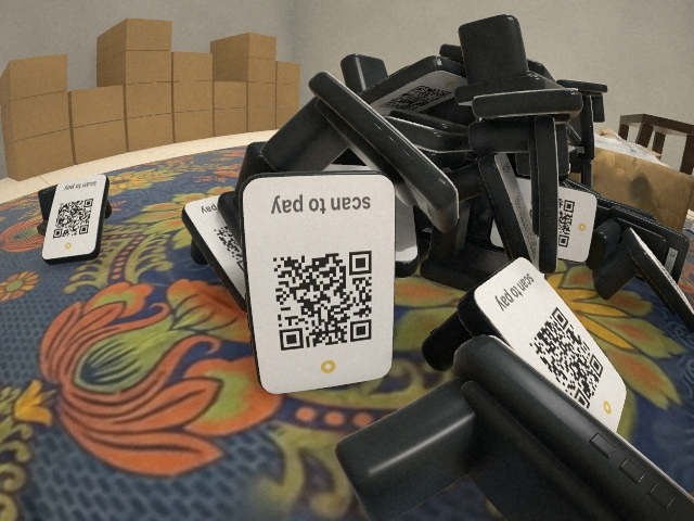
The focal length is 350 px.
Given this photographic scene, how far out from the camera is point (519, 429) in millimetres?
114

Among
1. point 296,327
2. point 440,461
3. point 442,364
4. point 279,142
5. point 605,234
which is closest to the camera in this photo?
point 440,461

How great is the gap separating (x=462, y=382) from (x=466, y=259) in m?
0.277

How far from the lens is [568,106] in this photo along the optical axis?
224 mm

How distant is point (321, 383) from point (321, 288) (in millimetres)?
72

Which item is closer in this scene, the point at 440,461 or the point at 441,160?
the point at 440,461

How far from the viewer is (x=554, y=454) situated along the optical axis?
0.100m

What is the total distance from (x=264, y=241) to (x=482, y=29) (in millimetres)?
290

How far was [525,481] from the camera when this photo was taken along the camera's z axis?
110 mm

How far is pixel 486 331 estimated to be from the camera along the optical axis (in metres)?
0.193

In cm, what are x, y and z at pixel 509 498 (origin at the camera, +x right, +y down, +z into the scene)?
(7.6, 11.2, 12.6)

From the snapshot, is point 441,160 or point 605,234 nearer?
point 441,160

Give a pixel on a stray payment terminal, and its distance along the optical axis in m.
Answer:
(74, 217), 0.415 m

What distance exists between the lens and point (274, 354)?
0.740 feet

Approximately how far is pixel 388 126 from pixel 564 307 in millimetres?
191

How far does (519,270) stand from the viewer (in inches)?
9.49

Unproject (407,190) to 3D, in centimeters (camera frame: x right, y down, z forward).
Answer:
(4.5, -5.2, 25.5)

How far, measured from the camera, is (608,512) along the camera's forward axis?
0.238ft

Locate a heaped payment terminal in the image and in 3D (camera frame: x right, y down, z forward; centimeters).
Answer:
[356, 127], at (0.6, -9.3, 23.3)
